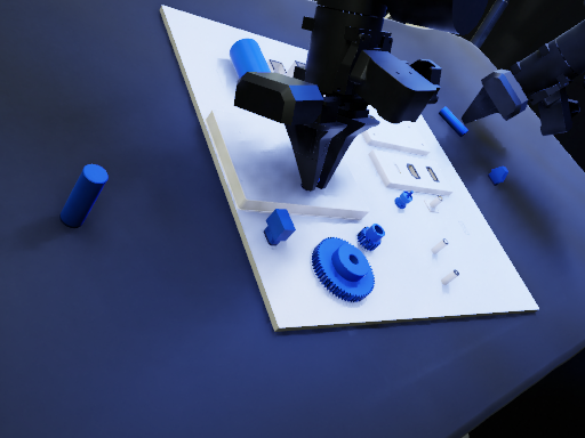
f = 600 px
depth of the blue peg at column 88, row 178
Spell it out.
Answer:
three hundred seventy-seven millimetres
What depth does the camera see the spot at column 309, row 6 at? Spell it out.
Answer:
eight hundred seventy-four millimetres
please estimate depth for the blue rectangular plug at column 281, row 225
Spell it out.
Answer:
four hundred eighty-four millimetres
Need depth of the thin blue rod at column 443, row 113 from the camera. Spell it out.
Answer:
eight hundred eighty-seven millimetres
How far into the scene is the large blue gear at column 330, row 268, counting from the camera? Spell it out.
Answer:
five hundred ten millimetres
